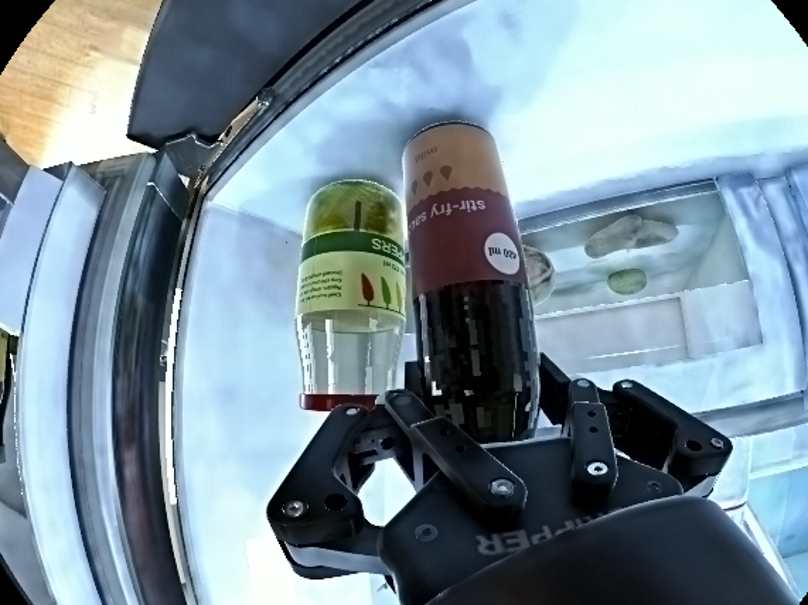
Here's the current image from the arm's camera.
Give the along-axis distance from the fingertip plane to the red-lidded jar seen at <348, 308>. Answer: 27 mm
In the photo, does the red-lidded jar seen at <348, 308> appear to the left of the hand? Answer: yep
